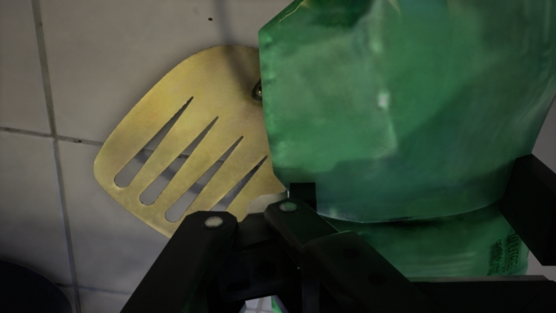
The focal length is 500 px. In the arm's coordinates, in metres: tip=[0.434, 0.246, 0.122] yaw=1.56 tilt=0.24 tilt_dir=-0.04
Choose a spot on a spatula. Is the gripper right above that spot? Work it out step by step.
Spatula: at (219, 90)
Where the gripper would land: (389, 121)
Gap right in the image: about -0.068 m
Gap up in the image: about 0.010 m
Image right, in the arm's axes = (cos(yaw), sin(yaw)) = (cos(1.56), sin(1.56)) = (0.011, 1.000)
Image up, in the arm's axes = (-sin(yaw), cos(yaw)) = (-1.000, 0.011)
Move = gap right * image right + gap up * image up = -0.068 * (0.011, 1.000) + 0.010 * (-1.000, 0.011) = (-0.011, -0.068) m
Goal = tip + move = (0.434, 0.246) + (-0.011, -0.068) = (0.423, 0.178) m
Length of the move = sqrt((-0.011)^2 + (-0.068)^2) = 0.069 m
Lined up (within 0.02 m)? 0.069 >= 0.02, so no
